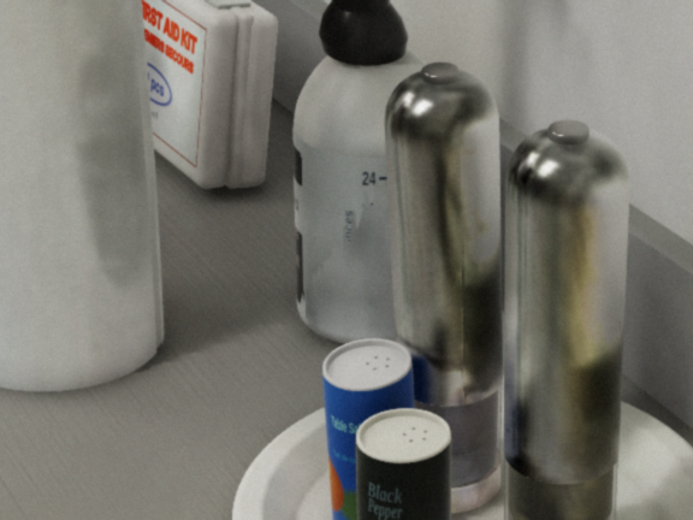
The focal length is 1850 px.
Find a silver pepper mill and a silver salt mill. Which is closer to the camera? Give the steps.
Silver pepper mill: pixel (569, 202), depth ≈ 73.9 cm
Silver salt mill: pixel (431, 317), depth ≈ 83.9 cm
Depths: 73.9 < 83.9
Closer to the camera: silver pepper mill
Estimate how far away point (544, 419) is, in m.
0.789
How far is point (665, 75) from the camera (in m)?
0.934
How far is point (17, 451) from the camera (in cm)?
94.5
